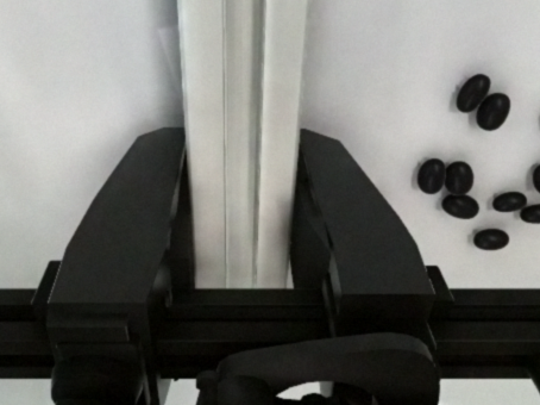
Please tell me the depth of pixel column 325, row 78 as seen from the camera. 0.106 metres.
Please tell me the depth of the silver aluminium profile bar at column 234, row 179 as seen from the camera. 0.097 metres.
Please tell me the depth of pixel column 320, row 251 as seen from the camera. 0.080 metres.
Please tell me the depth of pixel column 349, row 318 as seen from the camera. 0.074 metres.
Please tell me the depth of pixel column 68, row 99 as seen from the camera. 0.105 metres.
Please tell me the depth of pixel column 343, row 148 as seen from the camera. 0.100 metres.
